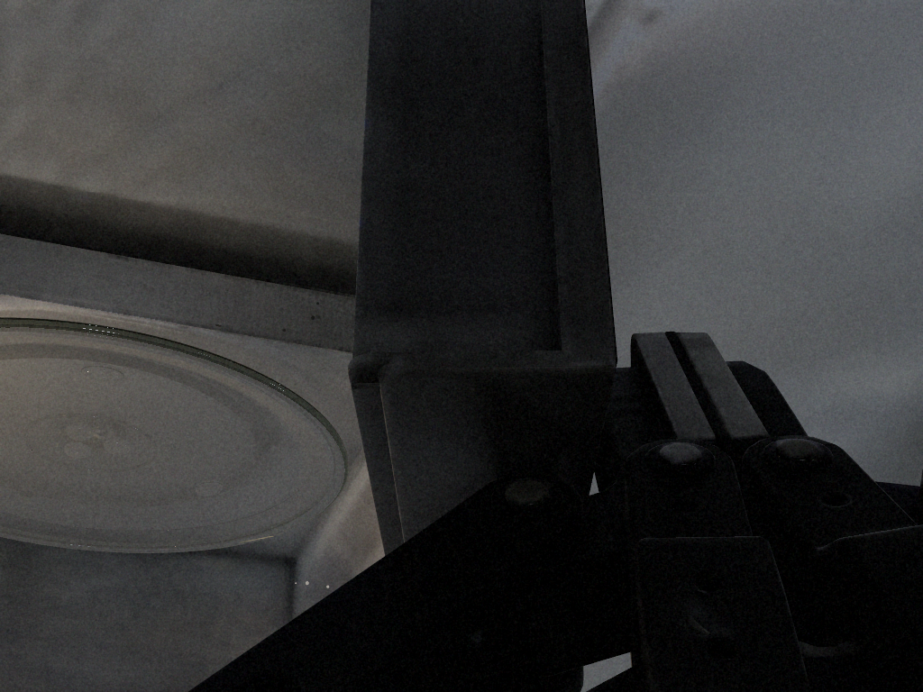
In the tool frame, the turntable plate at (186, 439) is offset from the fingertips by 165 millimeters left, 190 millimeters down and 350 millimeters forward.
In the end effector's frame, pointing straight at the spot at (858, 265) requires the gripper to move down.
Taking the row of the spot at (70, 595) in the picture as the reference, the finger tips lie above it.
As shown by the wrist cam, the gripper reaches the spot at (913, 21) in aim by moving up.
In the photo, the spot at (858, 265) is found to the right of the gripper.
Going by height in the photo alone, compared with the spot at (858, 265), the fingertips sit lower.
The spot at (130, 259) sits 372 millimeters from the gripper's fingertips.
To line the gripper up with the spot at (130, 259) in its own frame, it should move 172 millimeters left and 84 millimeters down.
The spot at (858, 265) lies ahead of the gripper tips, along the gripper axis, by 347 millimeters.
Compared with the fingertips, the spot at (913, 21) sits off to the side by 137 millimeters right.
